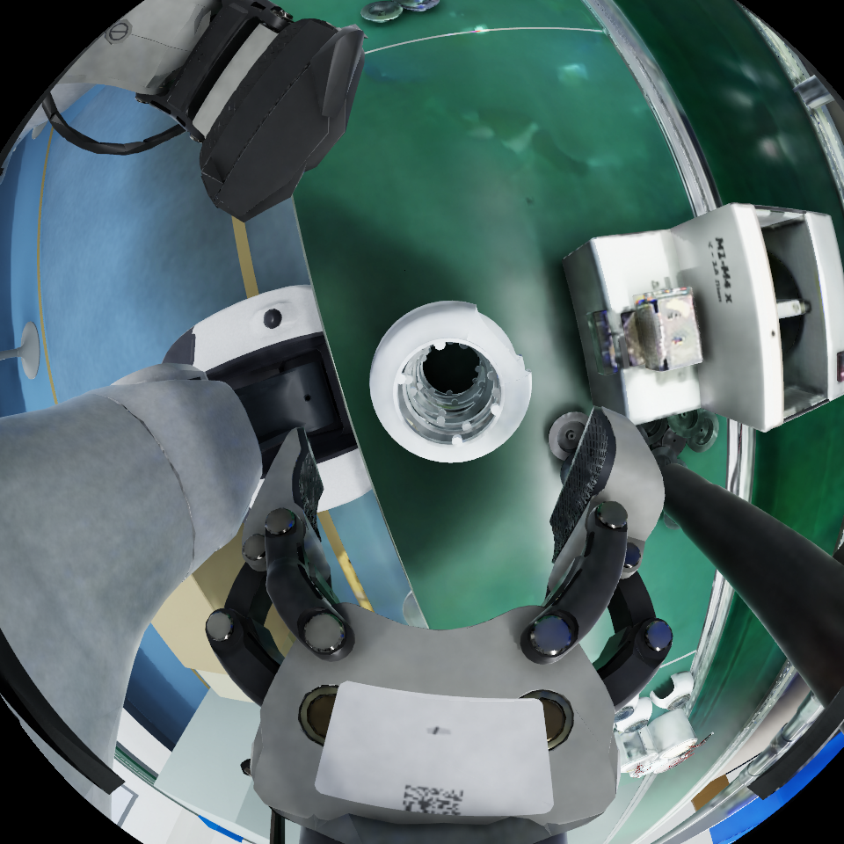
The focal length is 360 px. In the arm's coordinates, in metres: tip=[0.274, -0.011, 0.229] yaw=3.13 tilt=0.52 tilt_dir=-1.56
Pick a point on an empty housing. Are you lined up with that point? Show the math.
Empty housing: pixel (459, 321)
Where the gripper would land: (448, 377)
Error right in the image ≈ 0.006 m
Error up in the image ≈ 0.038 m
Image right, in the arm's axes = (cos(yaw), sin(yaw)) = (cos(3.13), sin(3.13)) = (-1.000, 0.012)
Image up, in the arm's axes = (-sin(yaw), cos(yaw)) = (-0.012, -1.000)
Move = error right × image right + error up × image up = 0.006 × (-1.000, 0.012) + 0.038 × (-0.012, -1.000) = (-0.006, -0.038) m
New position = tip + move = (0.274, -0.011) + (-0.006, -0.038) = (0.268, -0.049) m
Distance to move = √((-0.006)² + (-0.038)²) = 0.038 m
Lined up (within 0.02 m)? 0.038 ≥ 0.02, so no
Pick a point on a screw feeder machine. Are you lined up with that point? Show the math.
Screw feeder machine: pixel (738, 331)
Where the gripper would land: (448, 377)
Error right in the image ≈ 0.158 m
Error up in the image ≈ 0.047 m
Image right, in the arm's axes = (cos(yaw), sin(yaw)) = (cos(3.13), sin(3.13)) = (-1.000, 0.012)
Image up, in the arm's axes = (-sin(yaw), cos(yaw)) = (-0.012, -1.000)
Move = error right × image right + error up × image up = 0.158 × (-1.000, 0.012) + 0.047 × (-0.012, -1.000) = (-0.159, -0.045) m
New position = tip + move = (0.274, -0.011) + (-0.159, -0.045) = (0.115, -0.056) m
Distance to move = √((-0.159)² + (-0.045)²) = 0.165 m
Lined up (within 0.02 m)? 0.165 ≥ 0.02, so no
